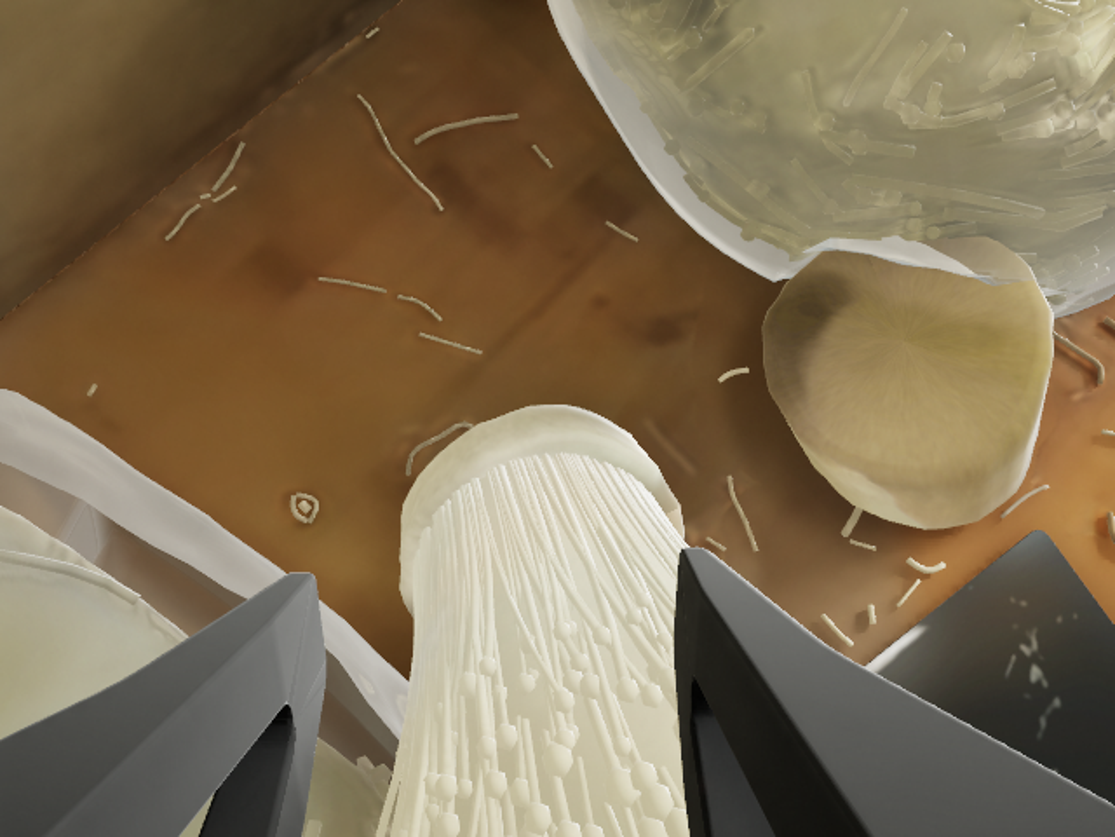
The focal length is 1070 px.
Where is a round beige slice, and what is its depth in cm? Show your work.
Position in the image: (945, 431)
Edges: (764, 370), (1039, 415)
Apparent size = sqrt((1039 - 764)**2 + (415 - 370)**2) = 279 px
Physical size ~ 7.5 cm
Depth = focal length * physical size / apparent size = 1070 * 7.5 / 279 = 28.8 cm
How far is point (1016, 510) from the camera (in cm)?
33.3
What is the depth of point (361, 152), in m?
0.360
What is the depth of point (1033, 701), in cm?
30.9
